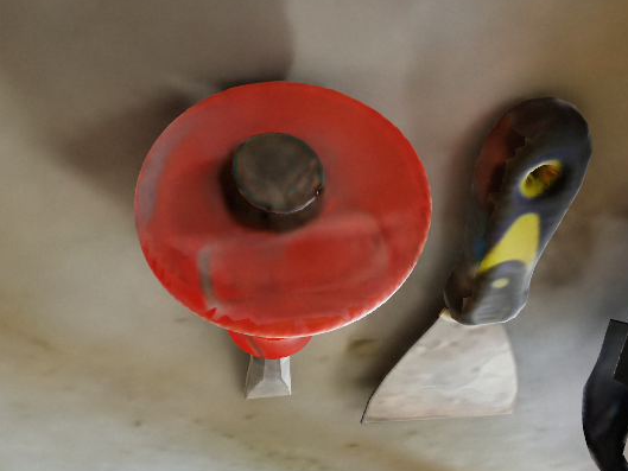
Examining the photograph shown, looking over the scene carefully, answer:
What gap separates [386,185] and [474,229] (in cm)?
8.2

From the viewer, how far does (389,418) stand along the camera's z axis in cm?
37.2

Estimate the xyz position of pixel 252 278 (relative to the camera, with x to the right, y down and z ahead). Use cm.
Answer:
(-1.6, 1.1, 17.2)

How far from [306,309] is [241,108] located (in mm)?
64

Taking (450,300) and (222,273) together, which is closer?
(222,273)

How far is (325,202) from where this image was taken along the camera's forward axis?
0.181 metres

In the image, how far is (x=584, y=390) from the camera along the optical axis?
0.344 meters

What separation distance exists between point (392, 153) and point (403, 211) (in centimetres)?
1.8

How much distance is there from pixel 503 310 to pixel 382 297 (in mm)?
134

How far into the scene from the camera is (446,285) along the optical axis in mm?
296

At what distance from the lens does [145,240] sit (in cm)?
17.3

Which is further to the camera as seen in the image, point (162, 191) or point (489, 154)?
point (489, 154)

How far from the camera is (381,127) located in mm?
195

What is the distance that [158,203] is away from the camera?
0.178 meters

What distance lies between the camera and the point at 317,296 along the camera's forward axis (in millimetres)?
169

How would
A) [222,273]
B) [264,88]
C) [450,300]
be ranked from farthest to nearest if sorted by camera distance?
[450,300]
[264,88]
[222,273]

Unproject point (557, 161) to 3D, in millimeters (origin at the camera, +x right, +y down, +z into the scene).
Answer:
(71, -22, 231)

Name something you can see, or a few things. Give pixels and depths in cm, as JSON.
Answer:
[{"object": "chisel", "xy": [341, 212], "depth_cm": 18.0}, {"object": "putty knife", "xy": [545, 137], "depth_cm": 22.3}]
